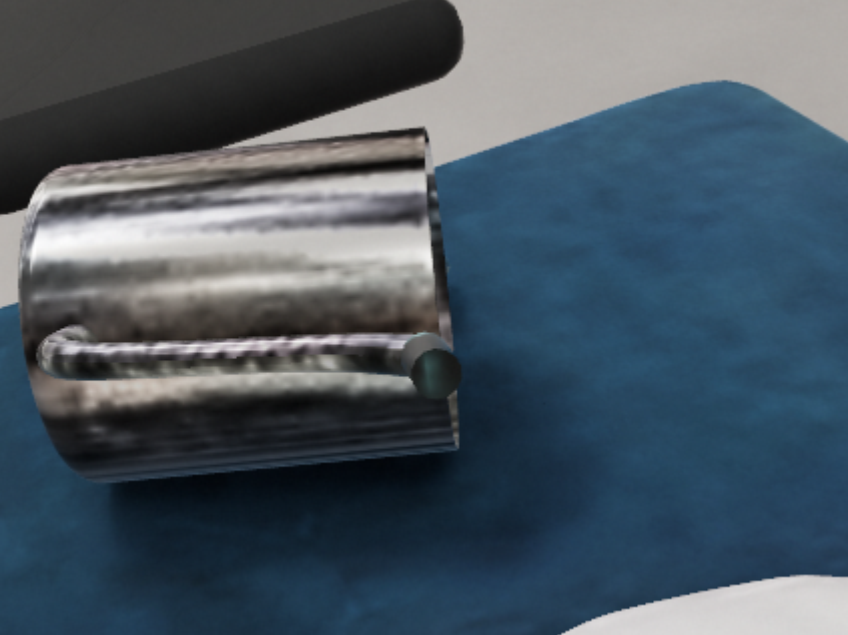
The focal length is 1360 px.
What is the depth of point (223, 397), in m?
0.26
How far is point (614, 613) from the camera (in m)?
0.24
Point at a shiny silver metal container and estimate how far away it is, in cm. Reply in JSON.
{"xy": [331, 285], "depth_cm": 24.8}
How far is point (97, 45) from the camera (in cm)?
107.7
